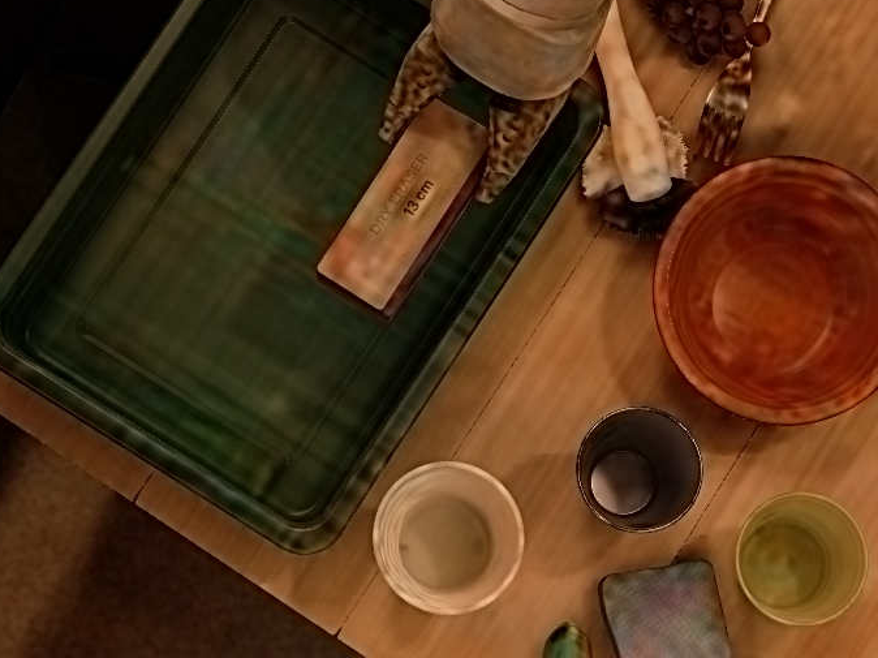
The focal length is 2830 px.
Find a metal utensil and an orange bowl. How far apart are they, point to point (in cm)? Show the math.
Metal utensil: pixel (737, 74), depth ≈ 181.8 cm
Orange bowl: pixel (767, 297), depth ≈ 179.7 cm
Difference across the image ≈ 14.4 cm
Depth difference = 181.8 − 179.7 = 2.1 cm
Distance = √(difference across the image² + depth difference²) = √(14.4² + 2.1²) = 14.6 cm
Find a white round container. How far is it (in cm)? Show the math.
Pixel: (476, 545)
Edge pixels: (394, 484), (502, 592)
Span in pixels = √((502 − 394)² + (592 − 484)²) = 153 px
True span ≈ 9.0 cm
Depth = focal length × true span ÷ span in pixels = 2830 × 9.0 ÷ 153 = 166.5 cm
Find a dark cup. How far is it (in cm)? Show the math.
Pixel: (641, 480)
Edge pixels: (575, 469), (703, 469)
Span in pixels = 703 − 575 = 128 px
True span ≈ 7.6 cm
Depth = focal length × true span ÷ span in pixels = 2830 × 7.6 ÷ 128 = 168.0 cm
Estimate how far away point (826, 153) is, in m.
1.817
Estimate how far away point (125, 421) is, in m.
1.713
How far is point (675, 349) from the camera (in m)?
1.729
